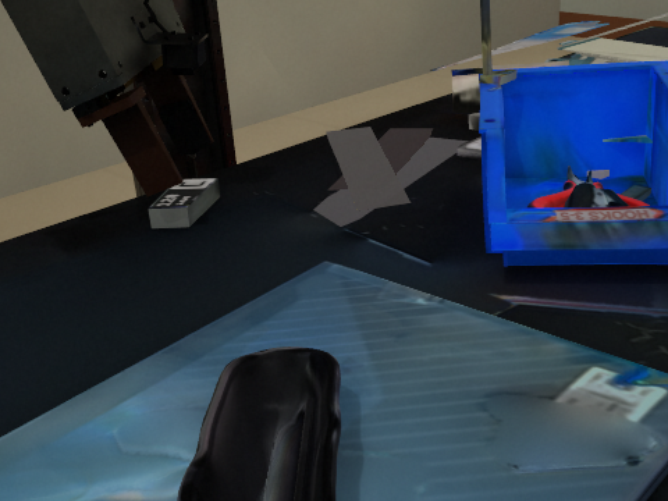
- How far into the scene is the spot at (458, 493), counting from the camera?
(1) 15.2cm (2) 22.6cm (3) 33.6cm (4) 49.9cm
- (3)
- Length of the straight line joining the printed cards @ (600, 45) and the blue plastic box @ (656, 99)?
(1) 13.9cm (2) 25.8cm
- (2)
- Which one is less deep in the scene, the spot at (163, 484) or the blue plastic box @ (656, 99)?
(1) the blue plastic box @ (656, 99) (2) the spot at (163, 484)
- (2)
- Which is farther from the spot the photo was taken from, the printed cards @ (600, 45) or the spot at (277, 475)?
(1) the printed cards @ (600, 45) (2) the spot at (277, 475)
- (1)
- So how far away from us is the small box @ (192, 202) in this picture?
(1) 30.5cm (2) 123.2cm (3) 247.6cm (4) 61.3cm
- (4)
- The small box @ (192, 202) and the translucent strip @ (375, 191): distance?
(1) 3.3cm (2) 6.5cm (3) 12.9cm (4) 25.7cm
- (3)
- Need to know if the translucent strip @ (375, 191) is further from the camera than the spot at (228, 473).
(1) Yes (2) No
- (1)
